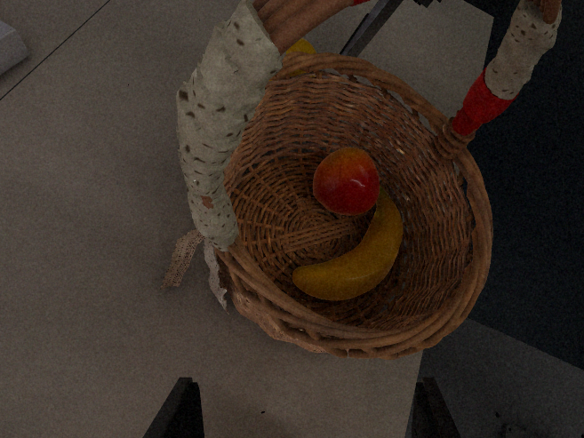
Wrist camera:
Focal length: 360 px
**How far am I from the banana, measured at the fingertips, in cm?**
15.7 cm

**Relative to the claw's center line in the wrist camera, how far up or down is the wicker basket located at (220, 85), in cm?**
Up by 10.2 cm

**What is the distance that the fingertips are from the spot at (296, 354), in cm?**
16.7 cm

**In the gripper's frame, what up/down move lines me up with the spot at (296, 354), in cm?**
Down by 9.2 cm

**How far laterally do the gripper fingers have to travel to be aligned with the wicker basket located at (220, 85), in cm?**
Left by 2.1 cm

